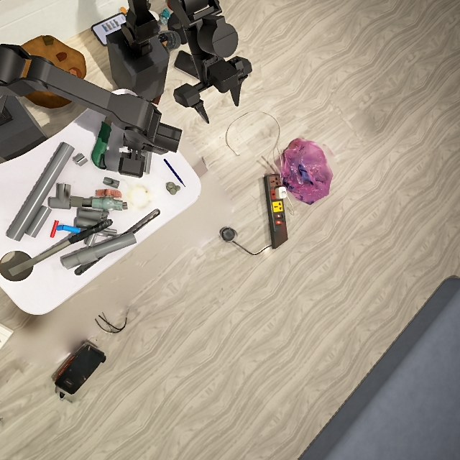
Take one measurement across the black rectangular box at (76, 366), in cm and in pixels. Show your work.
Real span: about 8.7 cm
Endpoints: (70, 360), (88, 377)
Apparent span = sqrt((88 - 70)^2 + (377 - 360)^2) = 25 px
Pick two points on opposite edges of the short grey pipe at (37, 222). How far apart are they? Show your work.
Real span: about 9.0 cm
Endpoints: (30, 235), (47, 207)
Apparent span = sqrt((47 - 30)^2 + (235 - 207)^2) = 33 px
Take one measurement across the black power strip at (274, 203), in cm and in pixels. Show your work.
Real span: about 30.2 cm
Endpoints: (271, 174), (280, 245)
Apparent span = sqrt((280 - 271)^2 + (245 - 174)^2) = 72 px
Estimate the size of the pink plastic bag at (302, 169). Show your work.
Real span: about 27.2 cm
Endpoints: (289, 143), (318, 200)
Apparent span = sqrt((318 - 289)^2 + (200 - 143)^2) = 64 px
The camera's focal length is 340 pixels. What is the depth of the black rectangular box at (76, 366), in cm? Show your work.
Distance from the camera = focal length * real span / apparent span = 340 * 8.7 / 25 = 118.3 cm
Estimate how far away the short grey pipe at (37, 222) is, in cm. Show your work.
Distance from the camera = focal length * real span / apparent span = 340 * 9.0 / 33 = 92.7 cm
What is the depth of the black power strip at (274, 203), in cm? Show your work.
Distance from the camera = focal length * real span / apparent span = 340 * 30.2 / 72 = 142.6 cm
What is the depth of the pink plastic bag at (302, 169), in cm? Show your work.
Distance from the camera = focal length * real span / apparent span = 340 * 27.2 / 64 = 144.5 cm
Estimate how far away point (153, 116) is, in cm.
74.6
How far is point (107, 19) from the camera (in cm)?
128.9
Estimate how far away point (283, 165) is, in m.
1.438
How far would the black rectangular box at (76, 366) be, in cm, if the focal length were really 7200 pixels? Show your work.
Distance from the camera = focal length * real span / apparent span = 7200 * 8.7 / 25 = 2505.6 cm
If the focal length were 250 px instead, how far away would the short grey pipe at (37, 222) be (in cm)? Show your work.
Distance from the camera = focal length * real span / apparent span = 250 * 9.0 / 33 = 68.2 cm
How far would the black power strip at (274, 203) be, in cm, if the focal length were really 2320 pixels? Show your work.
Distance from the camera = focal length * real span / apparent span = 2320 * 30.2 / 72 = 973.1 cm
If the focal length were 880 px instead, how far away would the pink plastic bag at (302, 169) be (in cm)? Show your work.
Distance from the camera = focal length * real span / apparent span = 880 * 27.2 / 64 = 374.0 cm
